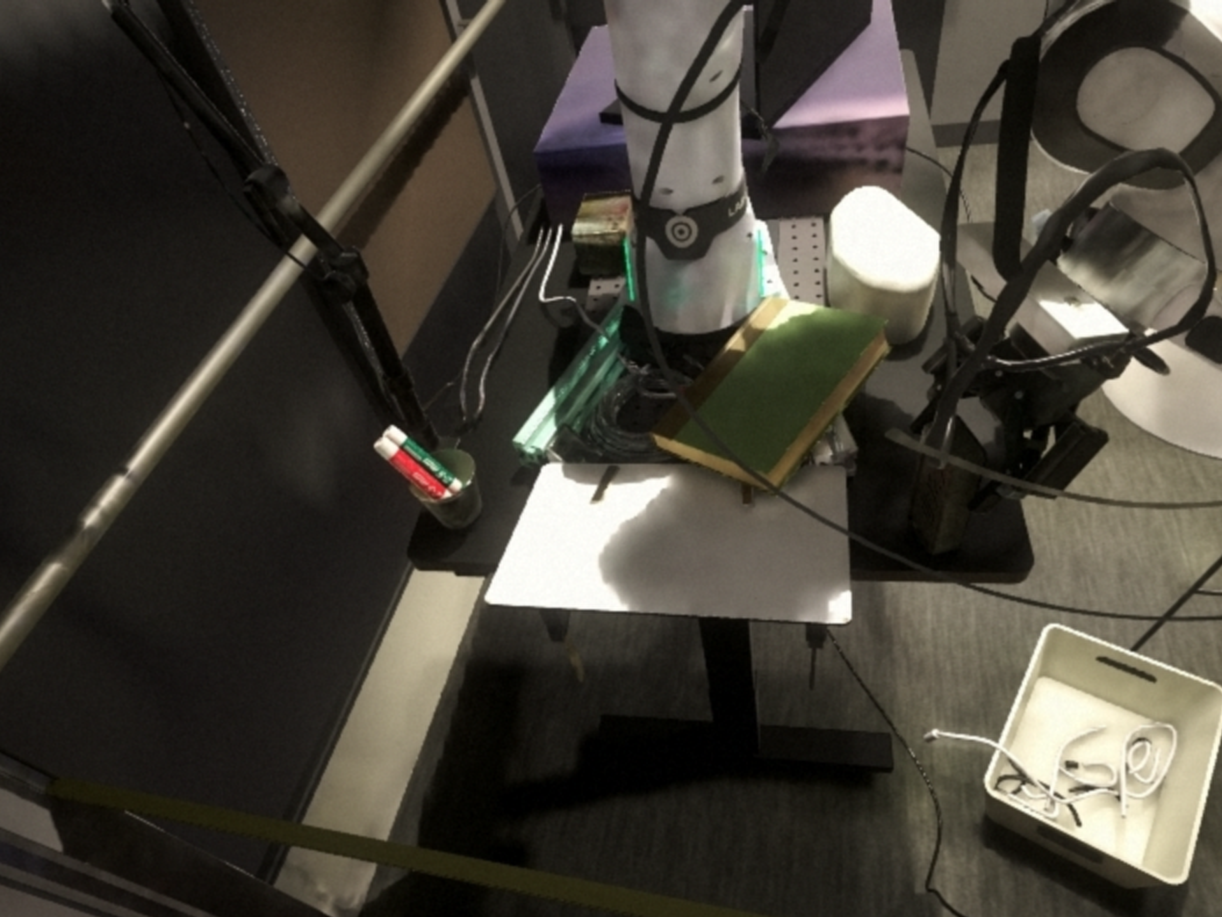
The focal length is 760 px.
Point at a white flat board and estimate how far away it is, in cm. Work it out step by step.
Position in the image: (689, 515)
Opposite edges: (514, 531), (849, 550)
Apparent size = sqrt((849 - 514)^2 + (550 - 531)^2) = 336 px
Actual size: about 30.0 cm
Distance = focal length * actual size / apparent size = 760 * 30.0 / 336 = 67.9 cm
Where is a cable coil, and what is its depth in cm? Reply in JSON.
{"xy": [639, 382], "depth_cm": 86.3}
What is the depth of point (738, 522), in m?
0.68
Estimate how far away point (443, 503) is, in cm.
75.5
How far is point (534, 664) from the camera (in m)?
1.82
